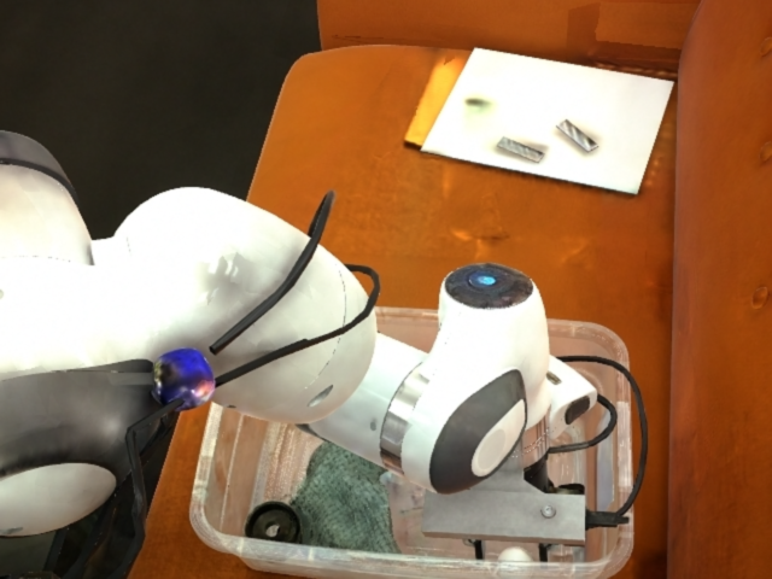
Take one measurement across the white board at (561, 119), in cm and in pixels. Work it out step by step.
Actual size ≈ 28.2 cm
Opposite edges: (448, 97), (656, 138)
Size in pixels = √((656 - 448)² + (138 - 97)²) = 212 px
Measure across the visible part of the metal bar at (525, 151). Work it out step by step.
Actual size ≈ 6.1 cm
Opposite edges: (499, 141), (541, 158)
Size in pixels = √((541 - 499)² + (158 - 141)²) = 45 px
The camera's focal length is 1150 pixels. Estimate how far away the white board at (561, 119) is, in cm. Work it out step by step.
Depth = focal length × actual size / size in pixels = 1150 × 28.2 / 212 = 153.0 cm
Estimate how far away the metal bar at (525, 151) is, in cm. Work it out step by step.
Depth = focal length × actual size / size in pixels = 1150 × 6.1 / 45 = 155.9 cm
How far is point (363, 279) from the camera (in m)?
1.39
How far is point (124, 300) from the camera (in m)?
0.57
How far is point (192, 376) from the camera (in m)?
0.54
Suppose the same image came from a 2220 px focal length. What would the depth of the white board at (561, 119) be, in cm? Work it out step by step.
Depth = focal length × actual size / size in pixels = 2220 × 28.2 / 212 = 295.3 cm
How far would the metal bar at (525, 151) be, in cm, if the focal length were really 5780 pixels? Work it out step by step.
Depth = focal length × actual size / size in pixels = 5780 × 6.1 / 45 = 783.5 cm
